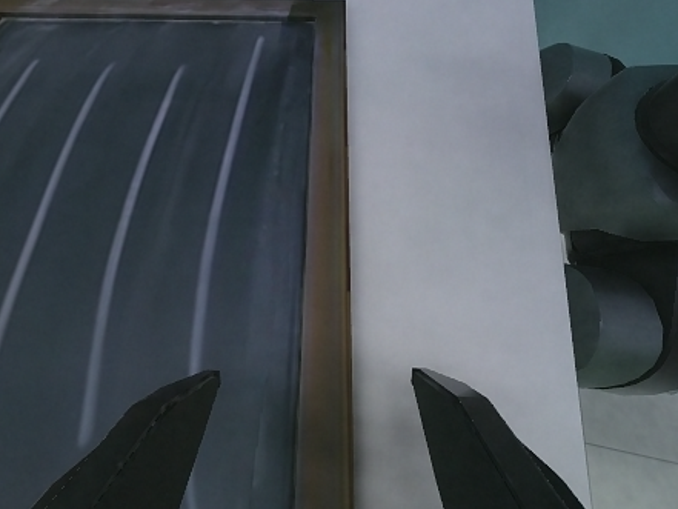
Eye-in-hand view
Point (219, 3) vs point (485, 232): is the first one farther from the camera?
Yes.
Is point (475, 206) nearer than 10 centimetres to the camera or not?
No.
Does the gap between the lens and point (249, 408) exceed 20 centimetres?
No.
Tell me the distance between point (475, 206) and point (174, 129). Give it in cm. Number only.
19.6
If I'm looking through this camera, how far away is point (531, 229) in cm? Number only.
17.3
